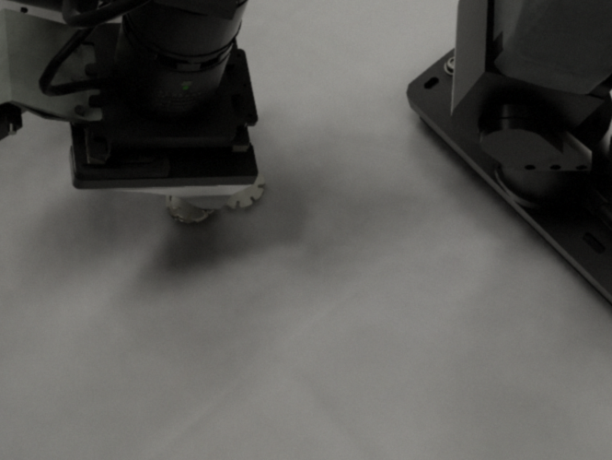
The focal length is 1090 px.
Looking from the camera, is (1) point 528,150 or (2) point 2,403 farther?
(2) point 2,403

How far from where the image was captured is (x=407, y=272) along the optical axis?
26.18 inches

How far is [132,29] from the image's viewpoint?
1.749ft

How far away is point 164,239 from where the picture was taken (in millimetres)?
707

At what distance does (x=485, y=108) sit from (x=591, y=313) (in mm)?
163

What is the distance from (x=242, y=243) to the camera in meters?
0.694

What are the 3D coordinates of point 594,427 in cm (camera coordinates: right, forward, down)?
(16.0, 60.6, 10.9)

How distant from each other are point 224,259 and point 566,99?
25.8cm

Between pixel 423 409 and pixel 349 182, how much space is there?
0.513 ft

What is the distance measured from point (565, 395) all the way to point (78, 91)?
12.39 inches

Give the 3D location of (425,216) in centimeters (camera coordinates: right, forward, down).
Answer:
(7.4, 67.8, -0.9)

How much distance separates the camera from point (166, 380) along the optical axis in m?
0.666

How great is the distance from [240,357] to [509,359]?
0.160m

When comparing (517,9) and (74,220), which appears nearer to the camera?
(517,9)

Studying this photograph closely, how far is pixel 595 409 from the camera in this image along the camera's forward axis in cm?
61.0

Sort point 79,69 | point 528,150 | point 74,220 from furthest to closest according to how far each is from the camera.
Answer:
point 74,220, point 79,69, point 528,150

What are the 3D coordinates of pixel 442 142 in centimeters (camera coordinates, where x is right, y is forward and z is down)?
(8.7, 69.7, -5.6)

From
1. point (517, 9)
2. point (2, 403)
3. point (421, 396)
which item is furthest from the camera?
point (2, 403)

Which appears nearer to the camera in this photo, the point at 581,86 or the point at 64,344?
the point at 581,86

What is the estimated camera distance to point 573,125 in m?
0.545

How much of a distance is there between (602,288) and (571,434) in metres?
0.083

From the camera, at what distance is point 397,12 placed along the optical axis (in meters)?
0.745

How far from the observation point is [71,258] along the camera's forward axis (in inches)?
28.10
